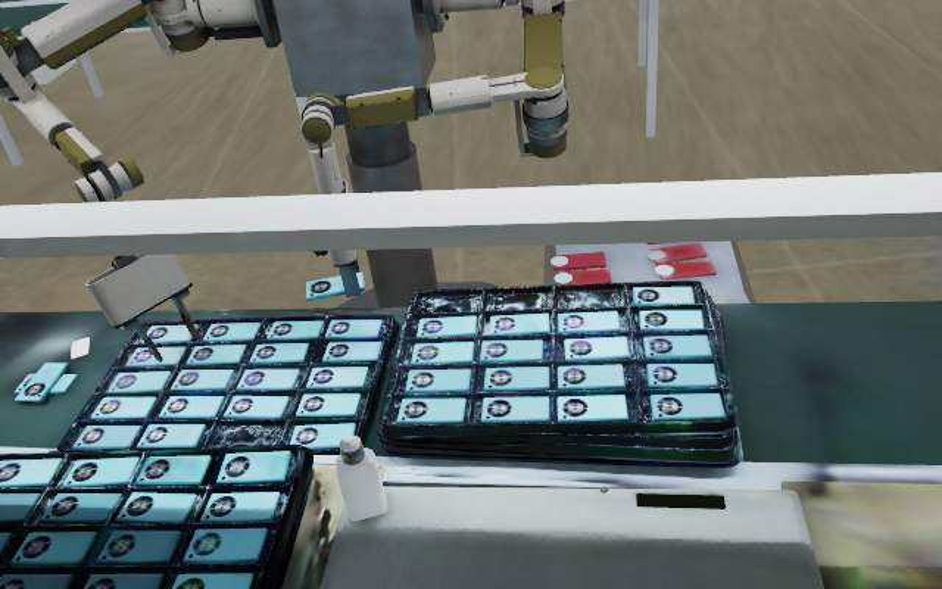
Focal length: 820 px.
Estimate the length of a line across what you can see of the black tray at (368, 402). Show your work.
Physical size ≈ 55.7 cm
Edges: (97, 385), (385, 380)
Apparent size = √((385 - 97)² + (385 - 380)²) = 288 px
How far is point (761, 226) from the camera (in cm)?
86.9
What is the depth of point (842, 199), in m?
0.87
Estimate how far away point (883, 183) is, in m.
0.89
